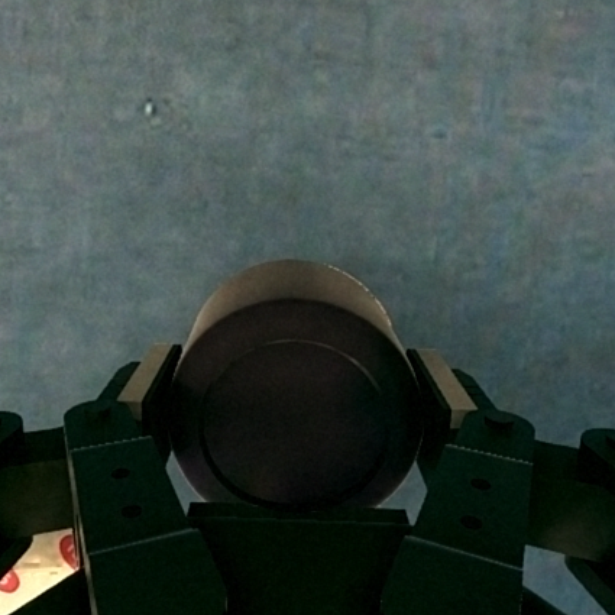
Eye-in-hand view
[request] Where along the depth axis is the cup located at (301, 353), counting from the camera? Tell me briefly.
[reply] 127 mm or so.
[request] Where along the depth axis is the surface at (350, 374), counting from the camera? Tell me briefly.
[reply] 128 mm or so.
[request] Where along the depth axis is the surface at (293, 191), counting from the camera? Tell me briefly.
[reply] 207 mm or so.
